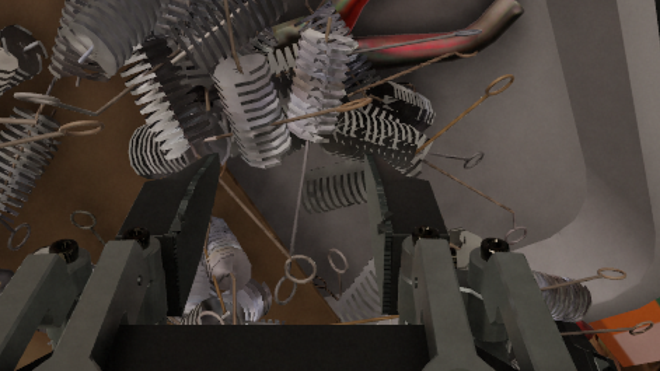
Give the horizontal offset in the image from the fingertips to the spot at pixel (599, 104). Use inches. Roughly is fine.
5 in right, more or less.
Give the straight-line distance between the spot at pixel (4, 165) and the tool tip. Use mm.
roughly 126 mm
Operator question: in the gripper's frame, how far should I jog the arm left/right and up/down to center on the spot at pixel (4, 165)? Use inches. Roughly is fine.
It's 4 in left and 1 in down in the gripper's frame.
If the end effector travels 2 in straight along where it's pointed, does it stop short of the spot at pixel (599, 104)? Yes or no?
yes
